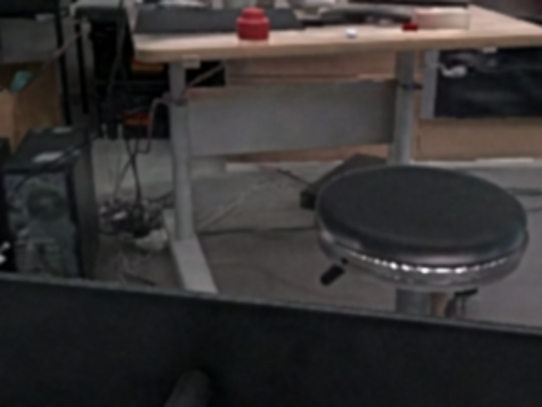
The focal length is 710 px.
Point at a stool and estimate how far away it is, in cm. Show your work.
Pixel: (394, 233)
Edges: (315, 227), (525, 251)
Size in the image = sqrt((525 - 315)**2 + (251 - 227)**2) = 211 px
Real size ~ 30.3 cm
Distance = focal length * real size / size in the image = 710 * 30.3 / 211 = 102.0 cm
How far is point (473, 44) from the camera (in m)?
1.39
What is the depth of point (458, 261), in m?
0.96
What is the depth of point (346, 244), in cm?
101.0
